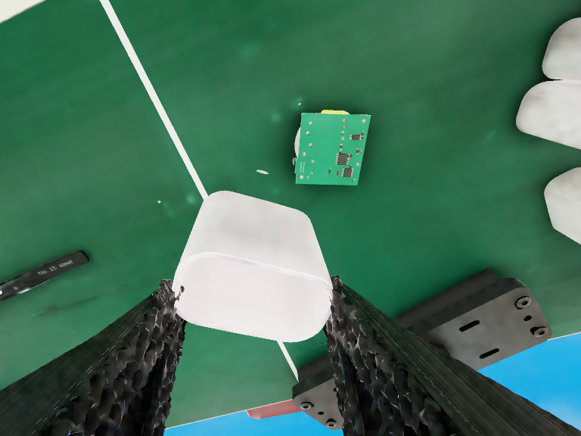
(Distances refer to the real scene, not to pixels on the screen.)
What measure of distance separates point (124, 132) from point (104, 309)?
0.479ft

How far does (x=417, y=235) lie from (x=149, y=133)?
0.611 feet

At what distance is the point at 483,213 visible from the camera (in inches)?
8.32

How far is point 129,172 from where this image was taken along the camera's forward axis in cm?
17.3

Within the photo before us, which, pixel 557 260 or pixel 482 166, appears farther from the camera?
pixel 557 260

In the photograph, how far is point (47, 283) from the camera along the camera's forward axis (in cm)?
20.6

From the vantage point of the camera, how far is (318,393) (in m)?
0.253

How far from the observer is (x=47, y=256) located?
19.6cm

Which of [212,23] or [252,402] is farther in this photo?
[252,402]

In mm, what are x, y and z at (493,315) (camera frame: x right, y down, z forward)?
(142, 69, 222)

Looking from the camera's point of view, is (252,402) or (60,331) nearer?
(60,331)

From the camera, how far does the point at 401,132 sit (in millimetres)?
179

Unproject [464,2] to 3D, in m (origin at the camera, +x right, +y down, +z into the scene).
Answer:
(0.083, -0.104, 0.151)

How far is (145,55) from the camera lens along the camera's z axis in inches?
5.74

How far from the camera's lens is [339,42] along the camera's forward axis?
6.03 inches

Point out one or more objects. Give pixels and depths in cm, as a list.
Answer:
- green circuit board (331, 145): 15.9 cm
- black tweezers (59, 266): 19.5 cm
- empty white housing (242, 249): 8.2 cm

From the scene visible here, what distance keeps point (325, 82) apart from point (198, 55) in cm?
6.8

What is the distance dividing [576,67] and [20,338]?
0.407 meters
